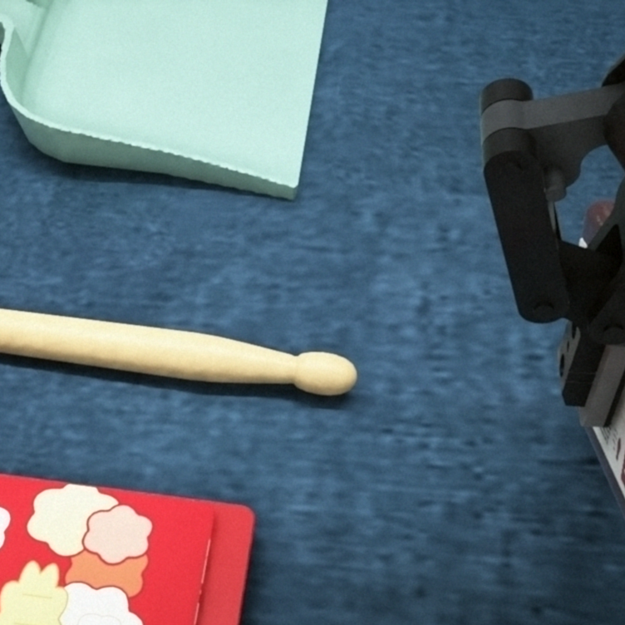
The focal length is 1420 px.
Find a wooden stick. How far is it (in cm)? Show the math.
Location: (216, 356)
Edge pixels: (32, 356), (38, 313)
Size in pixels = √((38 - 32)² + (356 - 313)²) = 43 px
Actual size ≈ 1.6 cm
Distance = focal length · actual size / size in pixels = 1420 · 1.6 / 43 = 52.8 cm
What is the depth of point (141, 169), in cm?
57.6
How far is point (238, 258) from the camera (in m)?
0.545
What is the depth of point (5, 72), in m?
0.580
